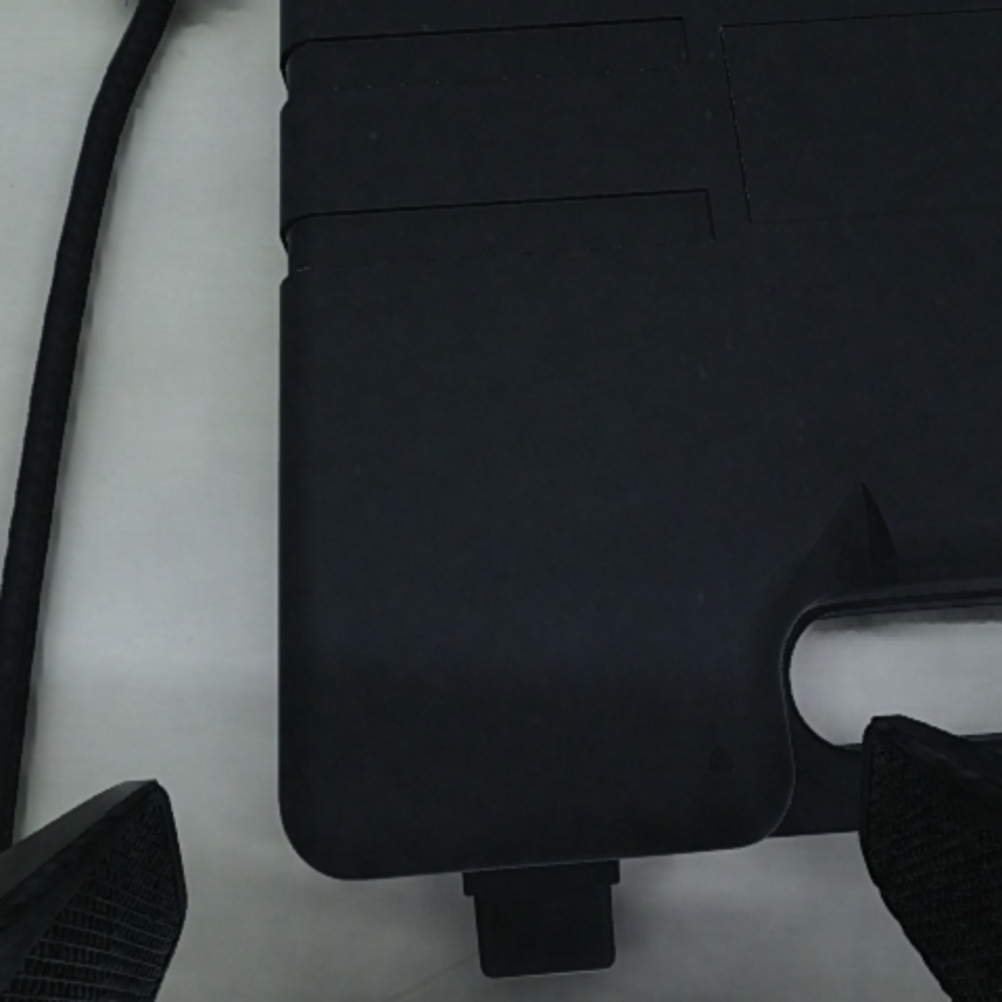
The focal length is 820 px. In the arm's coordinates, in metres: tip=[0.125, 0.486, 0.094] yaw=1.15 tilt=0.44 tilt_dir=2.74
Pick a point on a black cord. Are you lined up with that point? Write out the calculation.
Black cord: pixel (32, 558)
Going straight down, the gripper lands at: (522, 806)
Error right in the image ≈ -0.108 m
Error up in the image ≈ 0.057 m
Image right, in the arm's axes = (cos(yaw), sin(yaw)) = (cos(1.15), sin(1.15)) = (0.408, 0.913)
Image up, in the arm's axes = (-sin(yaw), cos(yaw)) = (-0.913, 0.408)
Move = error right × image right + error up × image up = -0.108 × (0.408, 0.913) + 0.057 × (-0.913, 0.408) = (-0.096, -0.075) m
Target = tip + move = (0.125, 0.486) + (-0.096, -0.075) = (0.029, 0.411) m
Distance to move = √((-0.096)² + (-0.075)²) = 0.122 m
Lined up (within 0.02 m)? 0.122 ≥ 0.02, so no
